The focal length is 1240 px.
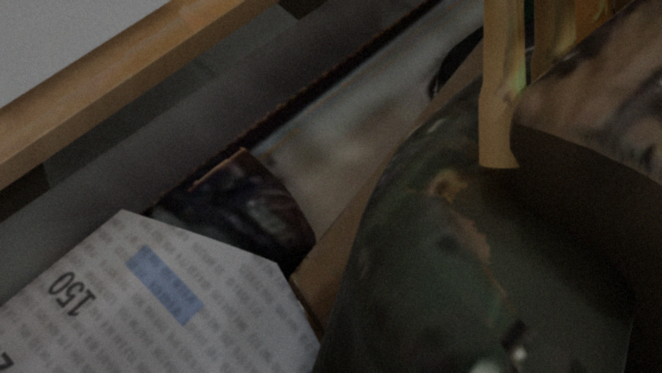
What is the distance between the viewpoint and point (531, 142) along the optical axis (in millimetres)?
479

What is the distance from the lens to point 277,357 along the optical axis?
57.3 cm

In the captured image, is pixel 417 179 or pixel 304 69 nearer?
pixel 417 179

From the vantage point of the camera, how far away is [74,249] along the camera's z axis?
0.617m

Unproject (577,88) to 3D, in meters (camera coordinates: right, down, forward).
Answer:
(0.094, -0.037, 0.470)

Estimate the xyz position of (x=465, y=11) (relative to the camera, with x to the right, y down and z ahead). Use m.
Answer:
(0.079, -0.103, 0.731)

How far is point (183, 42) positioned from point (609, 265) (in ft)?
0.738

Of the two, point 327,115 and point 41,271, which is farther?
point 327,115

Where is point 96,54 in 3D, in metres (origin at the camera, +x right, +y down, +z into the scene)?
(-0.109, -0.061, 0.577)

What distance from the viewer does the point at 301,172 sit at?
662 mm

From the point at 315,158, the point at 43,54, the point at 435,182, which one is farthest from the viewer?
the point at 315,158

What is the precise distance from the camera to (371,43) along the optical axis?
0.716m

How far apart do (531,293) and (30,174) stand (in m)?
0.297

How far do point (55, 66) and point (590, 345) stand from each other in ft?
0.883

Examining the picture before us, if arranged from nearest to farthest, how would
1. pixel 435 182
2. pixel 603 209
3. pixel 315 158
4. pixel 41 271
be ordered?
pixel 603 209
pixel 435 182
pixel 41 271
pixel 315 158

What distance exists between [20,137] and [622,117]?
0.862ft

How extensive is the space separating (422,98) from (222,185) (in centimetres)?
12.9

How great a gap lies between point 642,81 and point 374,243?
0.410 ft

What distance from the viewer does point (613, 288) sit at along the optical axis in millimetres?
488

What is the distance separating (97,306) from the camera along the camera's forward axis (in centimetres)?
59.6

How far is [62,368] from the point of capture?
0.579m

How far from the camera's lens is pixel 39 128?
552 millimetres

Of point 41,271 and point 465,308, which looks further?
point 41,271
